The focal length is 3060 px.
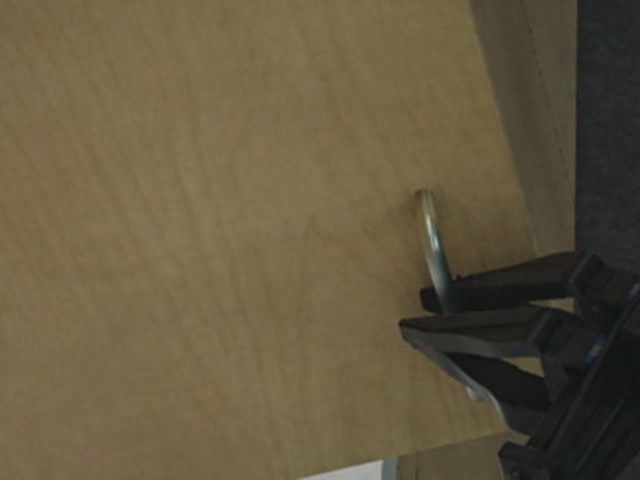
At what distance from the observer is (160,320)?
128.5 cm

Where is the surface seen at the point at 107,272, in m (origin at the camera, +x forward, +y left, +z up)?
(1.263, 0.088, -0.014)

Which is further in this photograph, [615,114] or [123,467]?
[615,114]

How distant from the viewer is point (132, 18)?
3.843 feet

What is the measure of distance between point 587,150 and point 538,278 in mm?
1993

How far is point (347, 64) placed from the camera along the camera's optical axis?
119.7cm

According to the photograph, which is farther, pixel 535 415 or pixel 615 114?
pixel 615 114

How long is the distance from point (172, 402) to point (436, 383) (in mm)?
115

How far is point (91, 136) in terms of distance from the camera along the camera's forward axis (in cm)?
121.1

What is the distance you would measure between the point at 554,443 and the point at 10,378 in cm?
26.5

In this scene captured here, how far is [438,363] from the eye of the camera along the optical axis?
1255 mm

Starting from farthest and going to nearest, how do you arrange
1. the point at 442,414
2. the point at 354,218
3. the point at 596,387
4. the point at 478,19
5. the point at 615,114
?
the point at 615,114, the point at 478,19, the point at 442,414, the point at 354,218, the point at 596,387

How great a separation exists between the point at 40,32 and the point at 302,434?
25.6 cm

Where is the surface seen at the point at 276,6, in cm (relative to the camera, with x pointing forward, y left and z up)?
(117.4, 1.7, 9.0)

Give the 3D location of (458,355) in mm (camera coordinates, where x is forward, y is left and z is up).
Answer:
(1243, -56, -47)

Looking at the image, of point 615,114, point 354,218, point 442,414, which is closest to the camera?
point 354,218

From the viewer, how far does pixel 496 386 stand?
123.4 cm

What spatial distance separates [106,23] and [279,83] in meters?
0.075

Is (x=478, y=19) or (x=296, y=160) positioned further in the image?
(x=478, y=19)

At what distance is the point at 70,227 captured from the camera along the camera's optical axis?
124.4cm

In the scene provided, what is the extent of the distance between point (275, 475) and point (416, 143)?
0.663 feet

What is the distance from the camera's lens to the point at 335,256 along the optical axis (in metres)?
1.269

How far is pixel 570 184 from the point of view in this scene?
295.8 centimetres
